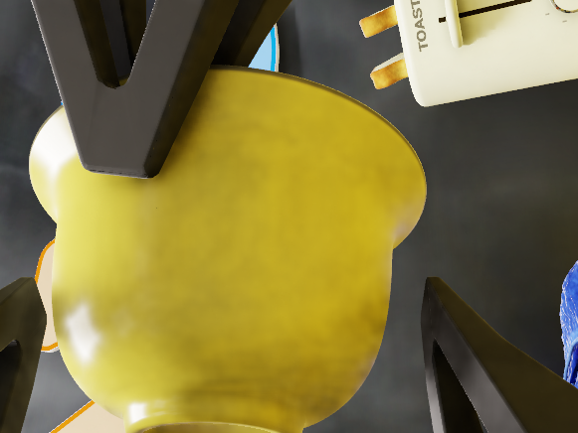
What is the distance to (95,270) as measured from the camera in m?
0.12

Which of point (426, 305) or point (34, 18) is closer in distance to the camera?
point (426, 305)

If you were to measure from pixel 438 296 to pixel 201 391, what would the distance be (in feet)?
0.17

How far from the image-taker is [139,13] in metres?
0.14

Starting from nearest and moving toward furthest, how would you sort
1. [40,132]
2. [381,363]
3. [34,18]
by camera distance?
[40,132] → [381,363] → [34,18]

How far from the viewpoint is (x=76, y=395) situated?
697mm

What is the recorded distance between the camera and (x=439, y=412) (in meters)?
0.14

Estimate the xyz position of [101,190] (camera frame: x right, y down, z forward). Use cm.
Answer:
(-3.4, -0.5, 12.3)

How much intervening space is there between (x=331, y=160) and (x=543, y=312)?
566 mm

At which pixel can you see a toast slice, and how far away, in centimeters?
(395, 72), 57.6 centimeters

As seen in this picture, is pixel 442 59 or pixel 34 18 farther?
pixel 34 18

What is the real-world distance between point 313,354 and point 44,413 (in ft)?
2.18

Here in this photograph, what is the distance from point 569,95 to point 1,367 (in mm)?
681

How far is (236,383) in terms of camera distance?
0.375 ft

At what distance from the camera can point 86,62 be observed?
0.382ft

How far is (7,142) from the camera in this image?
2.825ft

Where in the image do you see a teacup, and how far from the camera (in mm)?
[156, 319], 110 mm

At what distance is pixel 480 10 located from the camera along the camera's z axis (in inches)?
17.99

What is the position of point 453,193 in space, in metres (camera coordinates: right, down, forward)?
(0.169, -0.024, 0.677)
